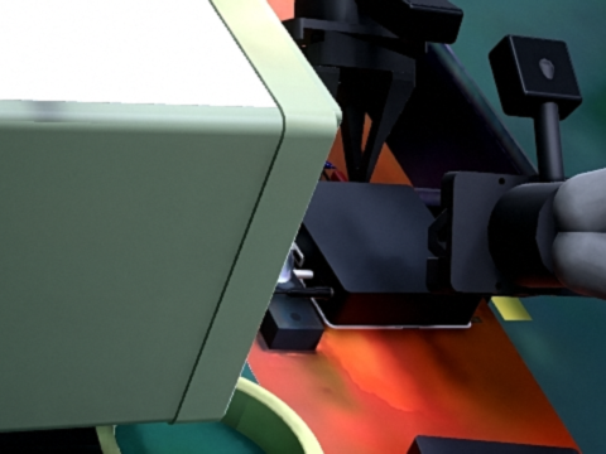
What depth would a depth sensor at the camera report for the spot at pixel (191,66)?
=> Around 62.7cm.
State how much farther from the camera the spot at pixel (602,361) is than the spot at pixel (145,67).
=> Something like 207.2cm.
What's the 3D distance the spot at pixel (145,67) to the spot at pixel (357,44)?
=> About 59.5cm.
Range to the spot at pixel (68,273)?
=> Estimated at 62.3cm.
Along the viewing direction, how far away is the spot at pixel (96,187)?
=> Looks like 60.4cm.
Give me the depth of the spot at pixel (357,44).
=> 120.3cm from the camera.
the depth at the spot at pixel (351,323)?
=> 113.2cm, roughly.
